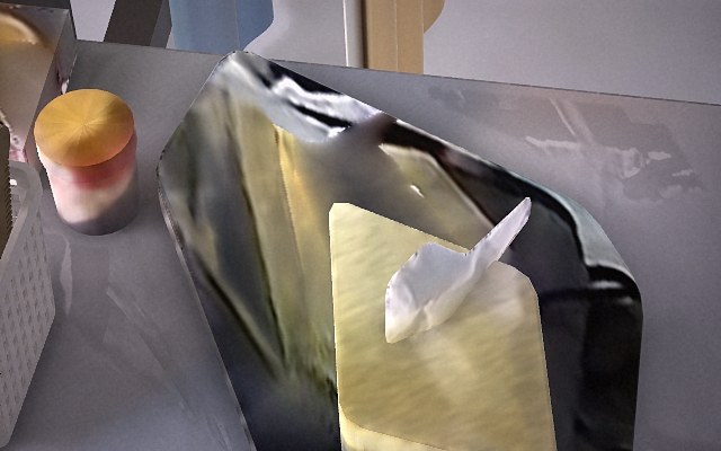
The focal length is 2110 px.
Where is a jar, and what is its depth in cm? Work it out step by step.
Location: (109, 215)
Edge pixels: (56, 206), (141, 188)
Span in the image = sqrt((141 - 56)^2 + (206 - 188)^2) = 87 px
Physical span ≈ 4.9 cm
Depth = focal length * physical span / span in the image = 2110 * 4.9 / 87 = 118.8 cm
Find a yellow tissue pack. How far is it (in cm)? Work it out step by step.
Location: (425, 377)
Edge pixels: (334, 332), (540, 322)
Span in the image = sqrt((540 - 334)^2 + (332 - 322)^2) = 206 px
Physical span ≈ 10.5 cm
Depth = focal length * physical span / span in the image = 2110 * 10.5 / 206 = 107.5 cm
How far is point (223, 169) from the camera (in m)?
1.206
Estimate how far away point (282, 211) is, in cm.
118.6
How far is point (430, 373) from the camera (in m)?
1.059
